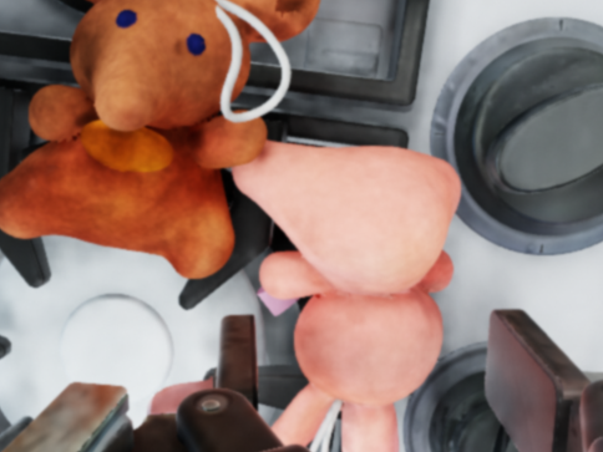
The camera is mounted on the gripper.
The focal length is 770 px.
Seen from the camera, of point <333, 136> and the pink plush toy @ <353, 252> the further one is point <333, 136>.
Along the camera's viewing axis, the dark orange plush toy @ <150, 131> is 15.4 cm out.
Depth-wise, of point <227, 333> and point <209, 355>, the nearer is point <227, 333>.
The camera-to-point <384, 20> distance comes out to 20.0 cm.
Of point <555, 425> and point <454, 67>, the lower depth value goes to point <555, 425>.
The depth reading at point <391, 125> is 19.9 cm.
